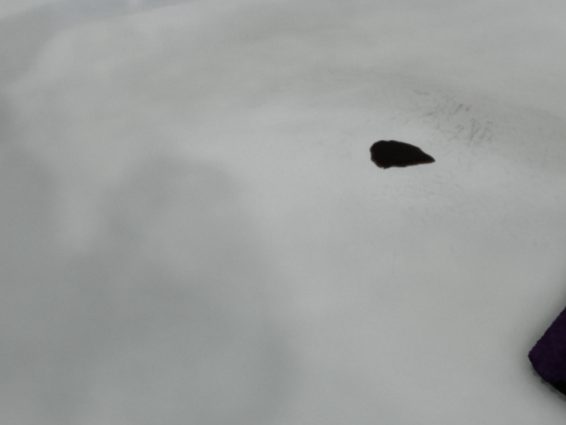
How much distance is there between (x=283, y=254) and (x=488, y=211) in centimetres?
11.1

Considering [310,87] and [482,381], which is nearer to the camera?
[482,381]

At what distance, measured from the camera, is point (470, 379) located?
196mm

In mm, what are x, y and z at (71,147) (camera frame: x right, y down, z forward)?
(-137, -42, 312)

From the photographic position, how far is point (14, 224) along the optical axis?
26.0cm

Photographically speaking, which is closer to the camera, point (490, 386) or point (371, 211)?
point (490, 386)

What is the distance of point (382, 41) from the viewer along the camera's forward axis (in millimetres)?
415

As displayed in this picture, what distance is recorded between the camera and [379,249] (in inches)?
9.65

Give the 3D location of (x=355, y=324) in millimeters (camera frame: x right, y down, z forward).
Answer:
(31, 48, 214)

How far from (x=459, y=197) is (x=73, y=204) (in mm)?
213

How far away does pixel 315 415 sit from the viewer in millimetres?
185

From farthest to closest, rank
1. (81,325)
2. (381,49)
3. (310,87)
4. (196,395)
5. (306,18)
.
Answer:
(306,18) > (381,49) > (310,87) > (81,325) > (196,395)

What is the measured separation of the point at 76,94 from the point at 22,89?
46mm

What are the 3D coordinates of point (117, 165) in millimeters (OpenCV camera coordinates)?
(-101, -29, 297)

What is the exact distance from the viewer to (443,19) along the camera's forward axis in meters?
0.445

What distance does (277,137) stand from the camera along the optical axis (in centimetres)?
31.6

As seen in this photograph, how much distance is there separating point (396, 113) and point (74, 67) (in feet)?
0.848

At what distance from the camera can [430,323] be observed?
214mm

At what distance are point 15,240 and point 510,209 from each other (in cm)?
26.0

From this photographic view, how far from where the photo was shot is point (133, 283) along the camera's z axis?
0.231m

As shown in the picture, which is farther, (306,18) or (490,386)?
(306,18)

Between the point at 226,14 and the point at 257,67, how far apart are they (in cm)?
11.4

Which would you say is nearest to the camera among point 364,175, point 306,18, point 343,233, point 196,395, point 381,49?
point 196,395
